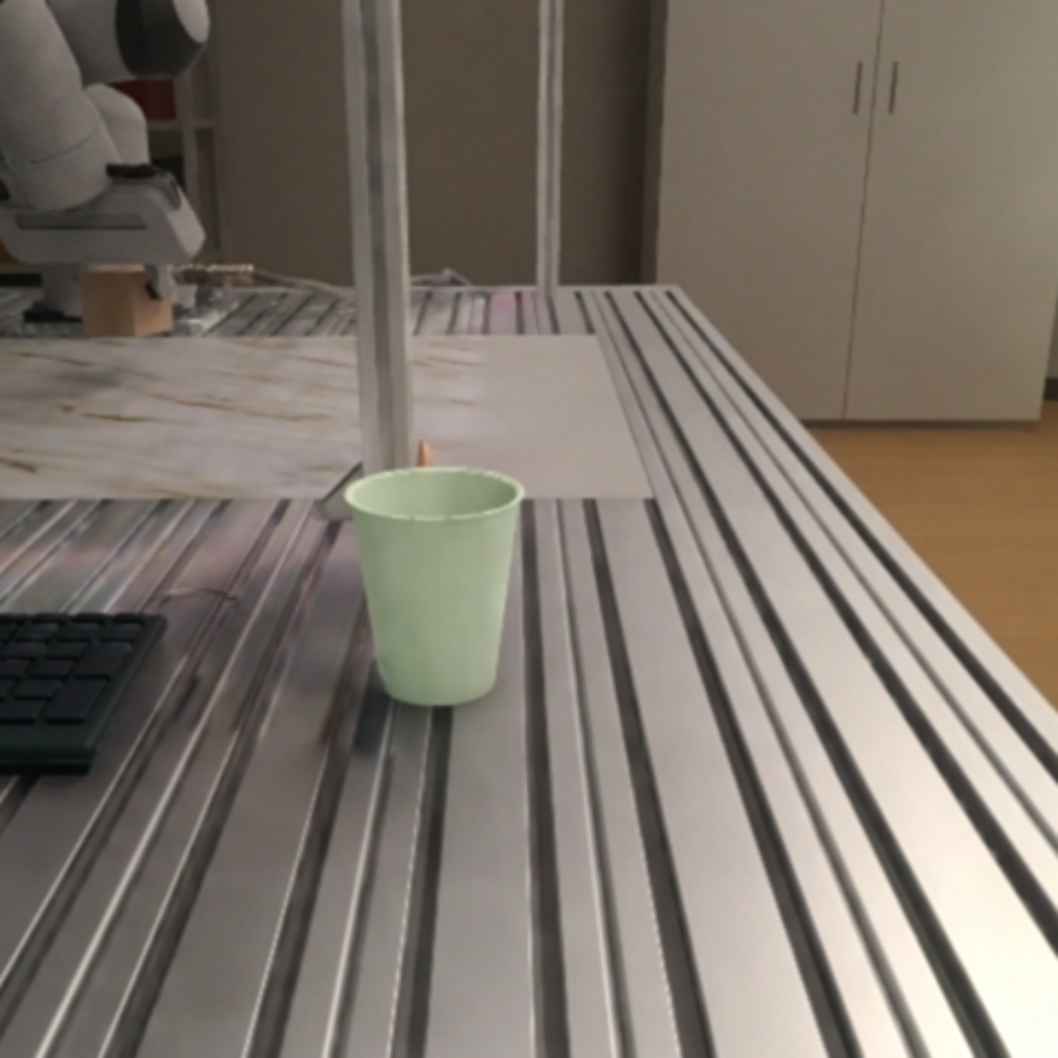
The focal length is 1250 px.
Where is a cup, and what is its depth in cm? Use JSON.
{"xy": [426, 600], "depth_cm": 52.6}
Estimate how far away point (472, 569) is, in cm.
52.4
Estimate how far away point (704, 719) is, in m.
0.53
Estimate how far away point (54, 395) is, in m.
1.14
